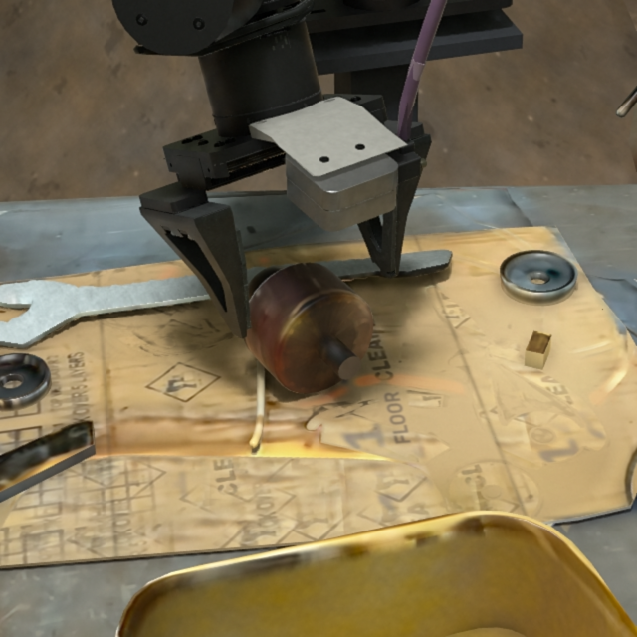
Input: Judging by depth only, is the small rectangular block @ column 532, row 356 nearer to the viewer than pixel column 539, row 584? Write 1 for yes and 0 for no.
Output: 0
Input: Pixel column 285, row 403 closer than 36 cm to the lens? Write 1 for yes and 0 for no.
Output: 0
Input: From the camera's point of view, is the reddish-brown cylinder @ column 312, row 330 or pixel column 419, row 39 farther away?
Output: the reddish-brown cylinder @ column 312, row 330
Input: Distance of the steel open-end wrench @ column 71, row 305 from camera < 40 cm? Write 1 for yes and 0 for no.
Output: 0
